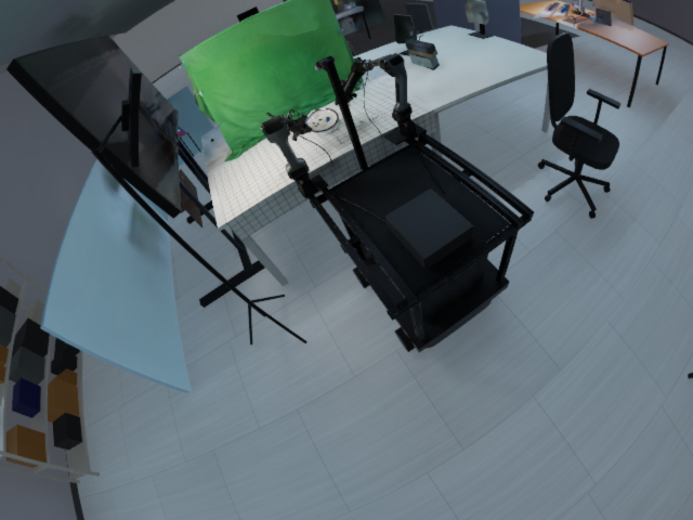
Does the camera see the surface at (192, 75) at a greater distance than the surface at (291, 63)? (Y/N)
=> N
So how far is the surface at (310, 0) from the white plate @ (319, 121)?
=> 83 cm
Estimate, in the real 3D scene, the distance from the surface at (301, 8) to the surface at (459, 93).
=> 110 cm
Could you tell me how far apart the surface at (401, 64) and the surface at (291, 63) really are?
=> 83 cm
